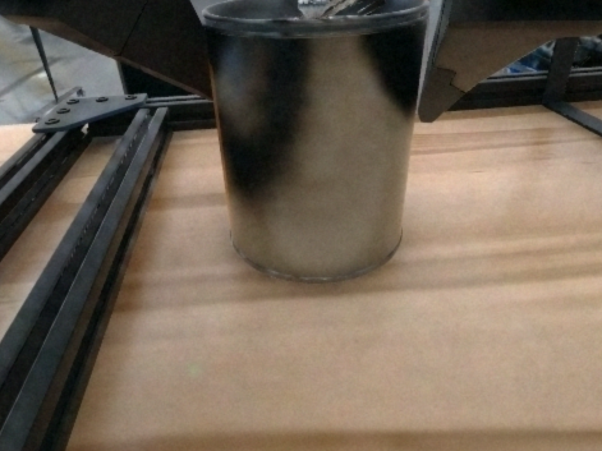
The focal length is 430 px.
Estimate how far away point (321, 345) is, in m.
0.137
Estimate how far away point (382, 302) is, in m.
0.153
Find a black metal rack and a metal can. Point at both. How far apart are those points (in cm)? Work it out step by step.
Black metal rack: at (554, 88), depth ≈ 30.8 cm
Metal can: at (302, 220), depth ≈ 14.8 cm
Offset across the image ≈ 21.0 cm
Depth offset = 30.8 - 14.8 = 16.0 cm
Distance = √(offset across the image² + depth offset²) = √(21.0² + 16.0²) = 26.4 cm
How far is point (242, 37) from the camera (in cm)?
12.3
